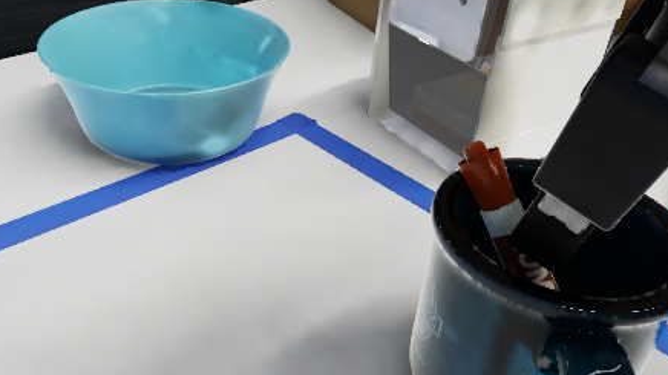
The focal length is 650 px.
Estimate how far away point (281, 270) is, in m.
0.371
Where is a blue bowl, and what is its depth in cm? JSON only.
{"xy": [124, 55], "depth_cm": 53.0}
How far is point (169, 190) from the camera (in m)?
0.431
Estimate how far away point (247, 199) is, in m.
0.427
